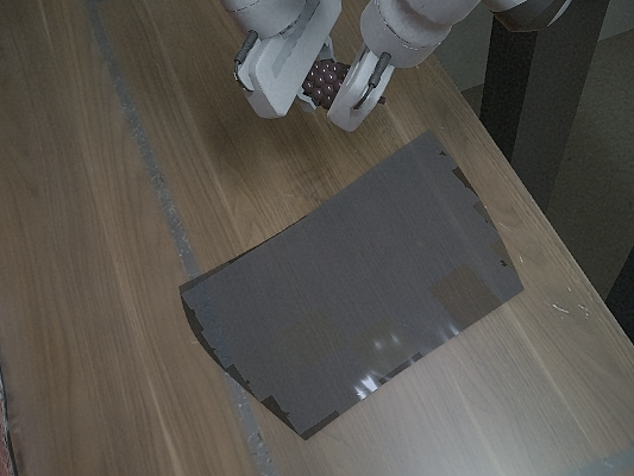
Which of the plastic wrap at [370, 308] and the surface at [332, 138] is at the greater distance from the camera?
A. the surface at [332, 138]
B. the plastic wrap at [370, 308]
Answer: A
If I'm looking through this camera, how far away is the surface at [288, 116]?
A. 45.7 inches
B. 94.2 inches
Answer: A
Distance of the surface at [237, 218] from the lens?
A. 42.2 inches
B. 25.7 inches
Answer: A
depth of the surface at [10, 276]
A. 41.7 inches
B. 9.0 inches
C. 19.4 inches
Answer: A
How far apart, point to point, are the plastic wrap at [370, 308] and the surface at [332, 138]?
A. 11.3 inches
B. 26.8 inches
C. 41.4 inches
D. 17.4 inches
Answer: A
